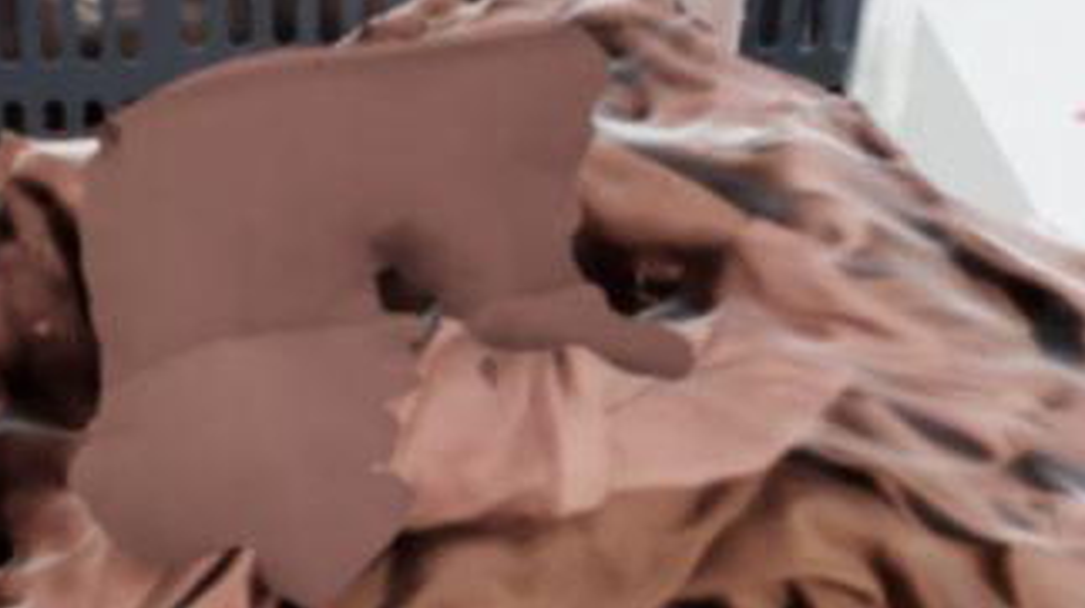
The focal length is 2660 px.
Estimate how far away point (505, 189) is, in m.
0.685
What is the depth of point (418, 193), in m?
0.677
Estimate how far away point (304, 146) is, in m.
0.665
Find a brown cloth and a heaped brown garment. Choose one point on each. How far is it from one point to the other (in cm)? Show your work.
Brown cloth: at (226, 344), depth: about 64.4 cm
Heaped brown garment: at (844, 404), depth: about 71.0 cm
Offset across the image: about 16.2 cm
Depth offset = 71.0 - 64.4 = 6.6 cm
Total distance = sqrt(offset across the image^2 + depth offset^2) = sqrt(16.2^2 + 6.6^2) = 17.5 cm
